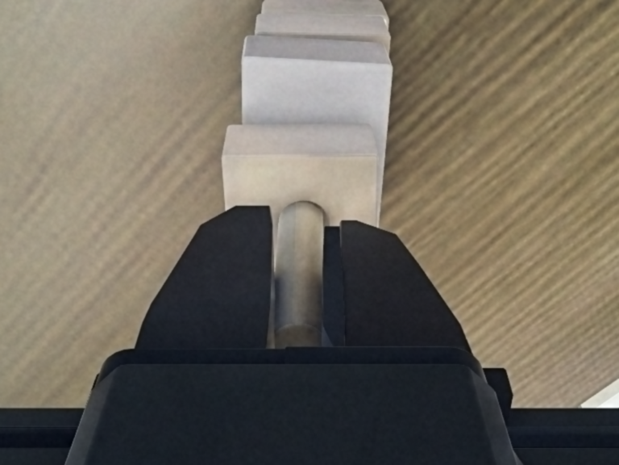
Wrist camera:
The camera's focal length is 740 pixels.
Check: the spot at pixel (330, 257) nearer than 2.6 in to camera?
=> Nope.
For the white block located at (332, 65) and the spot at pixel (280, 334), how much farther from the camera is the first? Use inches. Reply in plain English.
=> 1.3 in, approximately.
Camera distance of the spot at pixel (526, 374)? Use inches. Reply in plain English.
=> Looks like 9.9 in.
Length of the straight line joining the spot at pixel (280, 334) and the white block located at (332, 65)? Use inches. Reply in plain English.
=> My estimate is 2.3 in.
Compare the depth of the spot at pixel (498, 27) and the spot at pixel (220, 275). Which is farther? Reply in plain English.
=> Probably the spot at pixel (498, 27).
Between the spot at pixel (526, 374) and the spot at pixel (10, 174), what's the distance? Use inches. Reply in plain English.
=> About 6.9 in, straight-line.
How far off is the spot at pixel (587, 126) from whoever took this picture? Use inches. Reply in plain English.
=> I'd say 8.0 in.
